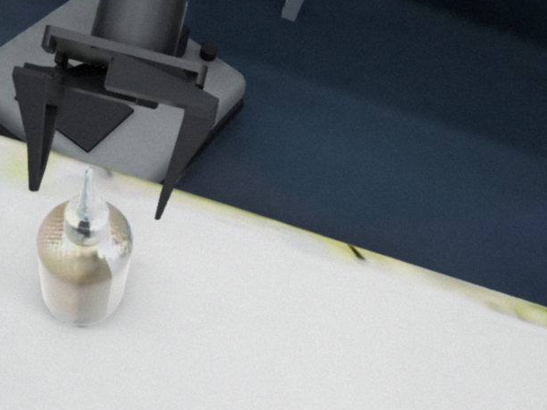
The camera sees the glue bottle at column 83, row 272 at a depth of 13.1 inches.
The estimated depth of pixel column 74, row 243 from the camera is 13.0 inches.
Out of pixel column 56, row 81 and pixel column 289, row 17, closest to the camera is pixel column 56, row 81.
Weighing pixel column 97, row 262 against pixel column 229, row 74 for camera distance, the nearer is pixel column 97, row 262.
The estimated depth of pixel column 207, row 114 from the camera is 13.6 inches.
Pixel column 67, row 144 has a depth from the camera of 44.1 inches.
